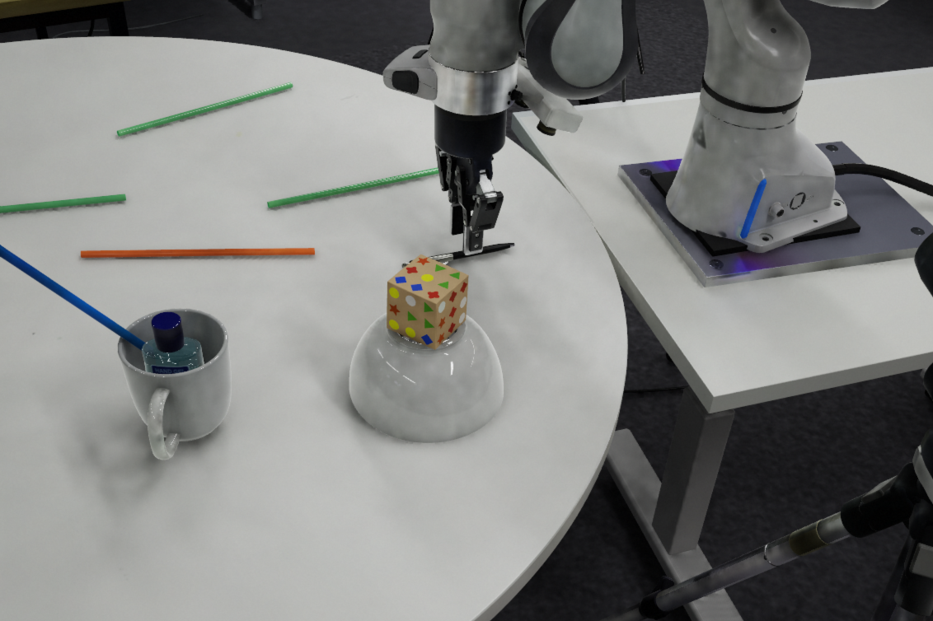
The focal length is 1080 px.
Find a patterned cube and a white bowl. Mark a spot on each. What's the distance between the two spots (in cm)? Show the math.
Patterned cube: at (414, 315), depth ≈ 96.5 cm
White bowl: at (461, 375), depth ≈ 99.0 cm
Difference in the image plane ≈ 6.7 cm
Depth difference = 99.0 - 96.5 = 2.5 cm
Distance = √(difference in the image plane² + depth difference²) = √(6.7² + 2.5²) = 7.2 cm
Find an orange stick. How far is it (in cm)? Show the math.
Position in the image: (255, 252)
Edges: (80, 254), (314, 251)
Size in the image = √((314 - 80)² + (254 - 251)²) = 234 px
Real size ≈ 25.0 cm
Depth = focal length × real size / size in the image = 1080 × 25.0 / 234 = 115.4 cm
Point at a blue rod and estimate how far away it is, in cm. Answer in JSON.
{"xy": [4, 253], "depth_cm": 84.0}
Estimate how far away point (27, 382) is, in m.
1.024
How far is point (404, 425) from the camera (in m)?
0.994
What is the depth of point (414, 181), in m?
1.337
